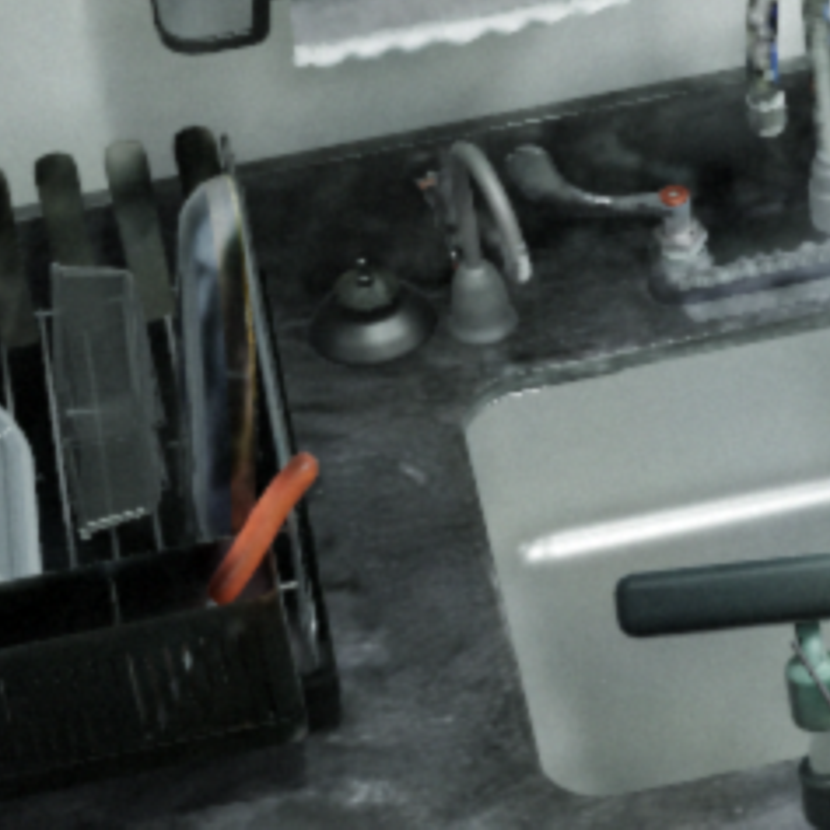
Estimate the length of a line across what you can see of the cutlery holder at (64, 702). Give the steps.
Physical size ≈ 12.1 cm
Opposite edges: (77, 568), (120, 776)
Apparent size = √((120 - 77)² + (776 - 568)²) = 212 px
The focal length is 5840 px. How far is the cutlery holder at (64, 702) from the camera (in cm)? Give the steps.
Distance from the camera = focal length × physical size / apparent size = 5840 × 12.1 / 212 = 333.3 cm
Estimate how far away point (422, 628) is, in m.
3.441
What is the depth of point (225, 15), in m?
3.357
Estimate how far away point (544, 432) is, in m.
3.657
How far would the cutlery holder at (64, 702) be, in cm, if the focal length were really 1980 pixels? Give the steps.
Distance from the camera = focal length × physical size / apparent size = 1980 × 12.1 / 212 = 113.0 cm
